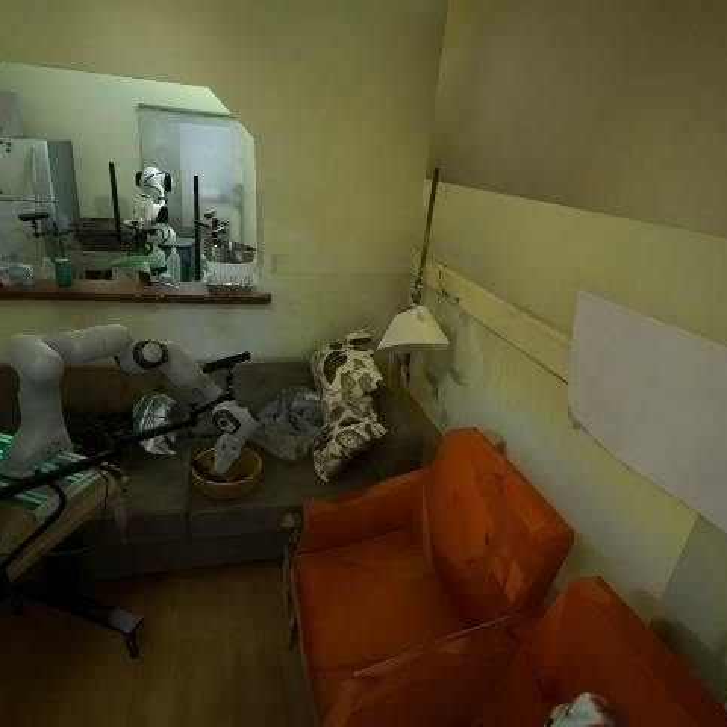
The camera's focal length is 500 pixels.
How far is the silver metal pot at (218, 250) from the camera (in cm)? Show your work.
Actual size ≈ 23.3 cm
Edge pixels: (204, 248), (254, 256)
Size in the image = √((254 − 204)² + (256 − 248)²) = 51 px
Depth = focal length × actual size / size in the image = 500 × 23.3 / 51 = 228.4 cm
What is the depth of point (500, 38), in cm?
182.5
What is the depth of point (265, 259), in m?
2.470
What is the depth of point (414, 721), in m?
1.187
